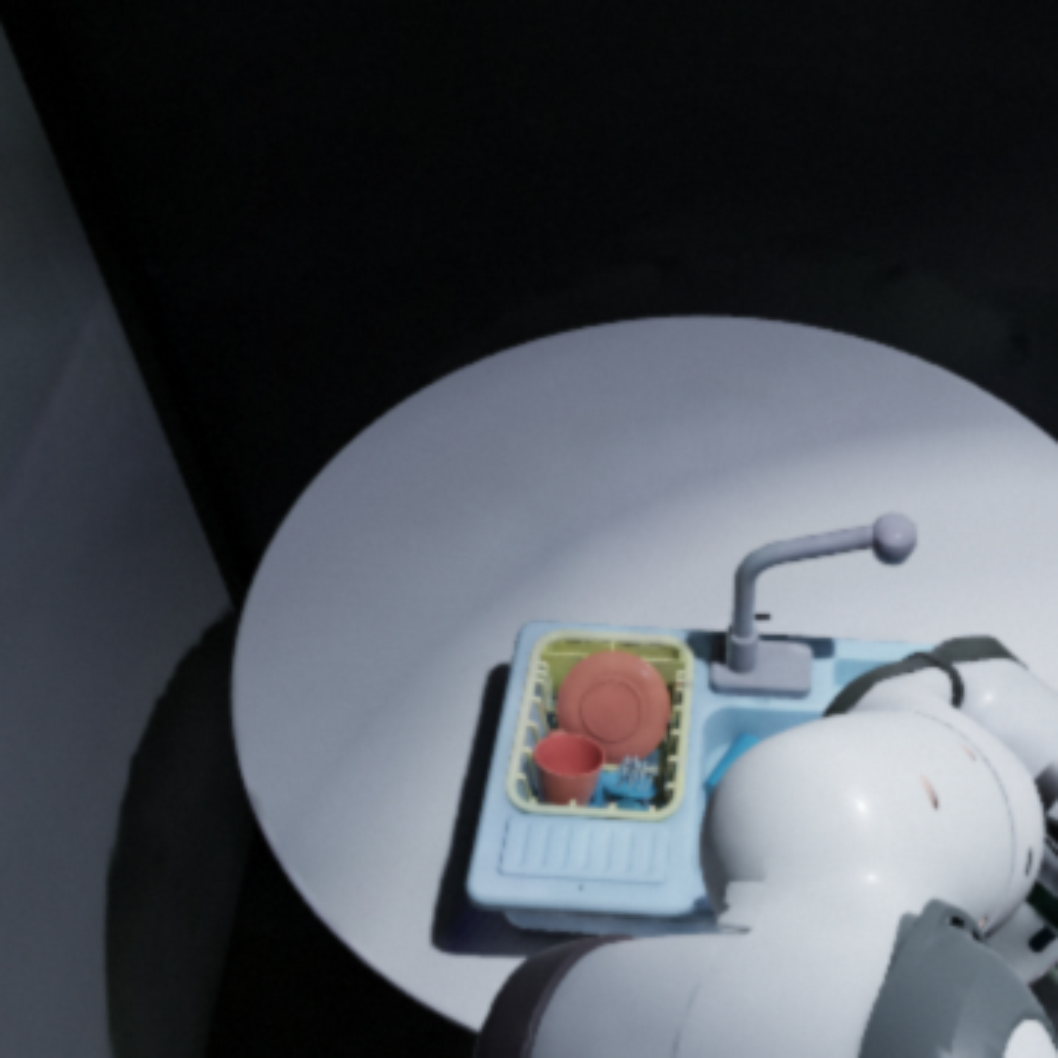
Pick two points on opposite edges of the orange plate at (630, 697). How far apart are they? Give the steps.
Physical size ~ 9.6 cm
Edges: (570, 670), (661, 737)
Size in the image = sqrt((661 - 570)**2 + (737 - 670)**2) = 113 px
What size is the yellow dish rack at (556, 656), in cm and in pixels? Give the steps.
Physical size ~ 14.1 cm
Edges: (517, 718), (690, 732)
Size in the image = sqrt((690 - 517)**2 + (732 - 718)**2) = 174 px
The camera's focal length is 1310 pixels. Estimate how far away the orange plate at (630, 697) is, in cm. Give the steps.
Distance from the camera = focal length * physical size / size in the image = 1310 * 9.6 / 113 = 111.3 cm
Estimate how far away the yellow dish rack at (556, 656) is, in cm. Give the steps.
Distance from the camera = focal length * physical size / size in the image = 1310 * 14.1 / 174 = 106.2 cm
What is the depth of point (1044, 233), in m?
1.860
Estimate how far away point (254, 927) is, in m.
2.147
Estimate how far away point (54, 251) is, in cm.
155.5
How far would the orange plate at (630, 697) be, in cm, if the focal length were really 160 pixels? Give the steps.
Distance from the camera = focal length * physical size / size in the image = 160 * 9.6 / 113 = 13.6 cm
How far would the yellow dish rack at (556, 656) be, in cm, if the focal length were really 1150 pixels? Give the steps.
Distance from the camera = focal length * physical size / size in the image = 1150 * 14.1 / 174 = 93.2 cm
